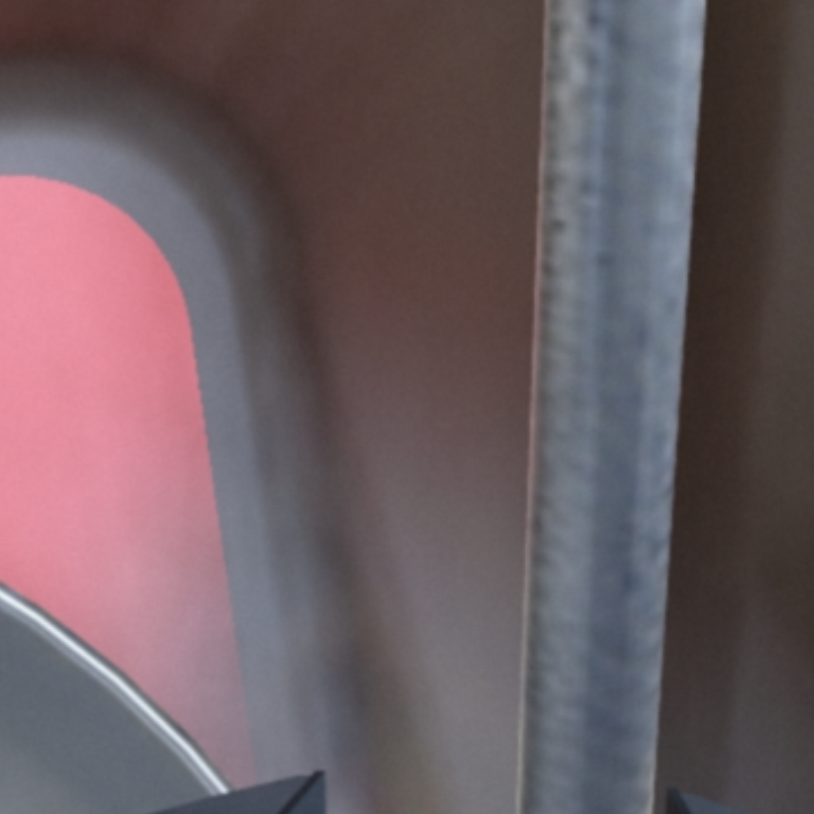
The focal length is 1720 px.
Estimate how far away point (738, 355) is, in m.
0.166
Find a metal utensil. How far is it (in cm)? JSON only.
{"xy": [612, 186], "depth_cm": 14.1}
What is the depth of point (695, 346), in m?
0.172
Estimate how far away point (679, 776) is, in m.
0.185
